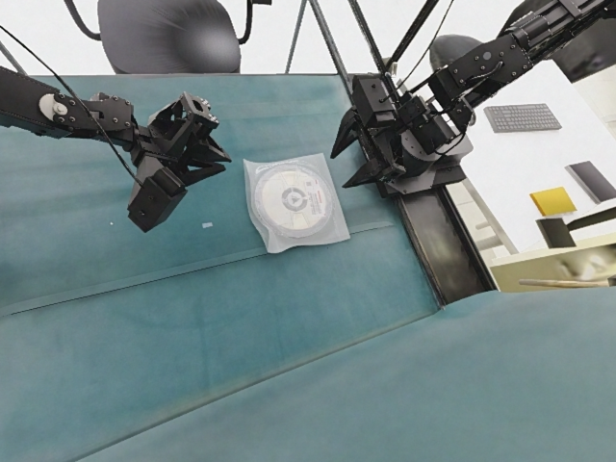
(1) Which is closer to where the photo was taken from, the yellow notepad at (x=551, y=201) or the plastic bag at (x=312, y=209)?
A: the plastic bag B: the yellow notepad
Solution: A
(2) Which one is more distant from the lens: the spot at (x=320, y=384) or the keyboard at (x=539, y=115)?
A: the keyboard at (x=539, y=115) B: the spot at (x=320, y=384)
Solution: A
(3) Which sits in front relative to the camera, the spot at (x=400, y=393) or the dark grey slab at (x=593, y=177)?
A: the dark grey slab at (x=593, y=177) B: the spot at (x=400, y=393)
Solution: B
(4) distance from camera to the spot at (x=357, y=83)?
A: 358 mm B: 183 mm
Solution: A
